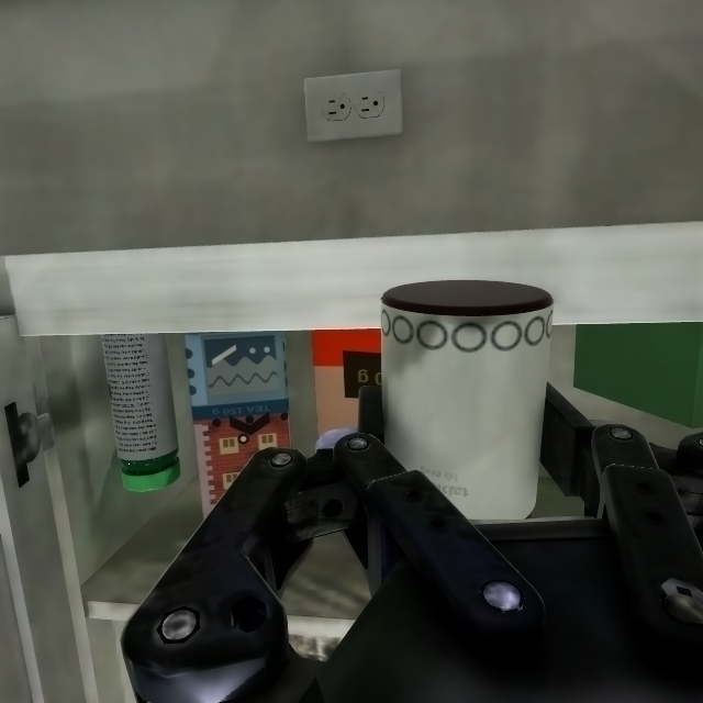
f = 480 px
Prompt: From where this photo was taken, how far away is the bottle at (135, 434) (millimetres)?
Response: roughly 440 mm

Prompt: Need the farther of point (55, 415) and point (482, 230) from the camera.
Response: point (482, 230)

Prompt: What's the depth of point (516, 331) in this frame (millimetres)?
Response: roughly 123 mm

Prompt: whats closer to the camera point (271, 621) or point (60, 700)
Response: point (271, 621)

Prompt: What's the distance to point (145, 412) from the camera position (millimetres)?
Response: roughly 439 mm

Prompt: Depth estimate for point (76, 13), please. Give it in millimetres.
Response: roughly 594 mm

